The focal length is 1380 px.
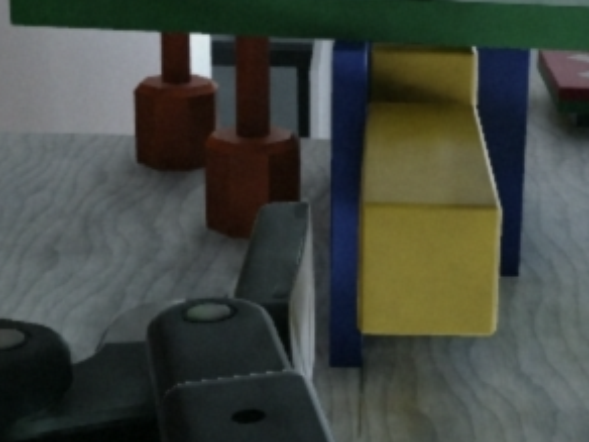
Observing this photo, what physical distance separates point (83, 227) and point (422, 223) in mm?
160

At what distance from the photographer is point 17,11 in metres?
0.259

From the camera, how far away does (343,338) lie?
0.257 metres

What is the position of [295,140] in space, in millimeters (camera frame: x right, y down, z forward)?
(0, -19, 330)

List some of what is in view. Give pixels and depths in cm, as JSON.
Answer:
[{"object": "slide", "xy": [428, 144], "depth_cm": 22.1}]

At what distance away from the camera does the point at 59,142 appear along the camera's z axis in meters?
0.410

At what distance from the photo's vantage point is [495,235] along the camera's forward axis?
19.2cm

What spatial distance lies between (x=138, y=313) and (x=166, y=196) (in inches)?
8.49

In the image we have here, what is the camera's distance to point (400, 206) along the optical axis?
0.630ft

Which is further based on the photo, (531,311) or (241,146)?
(241,146)

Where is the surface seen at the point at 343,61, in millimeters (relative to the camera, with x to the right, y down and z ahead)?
(9, -28, 241)

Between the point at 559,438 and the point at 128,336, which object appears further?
the point at 559,438

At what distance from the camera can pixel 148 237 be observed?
12.99 inches

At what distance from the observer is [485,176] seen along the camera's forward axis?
204 mm

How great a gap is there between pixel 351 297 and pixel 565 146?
0.173m

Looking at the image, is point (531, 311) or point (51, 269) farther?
point (51, 269)

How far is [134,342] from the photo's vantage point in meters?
0.139

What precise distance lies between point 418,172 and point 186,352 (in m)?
0.091
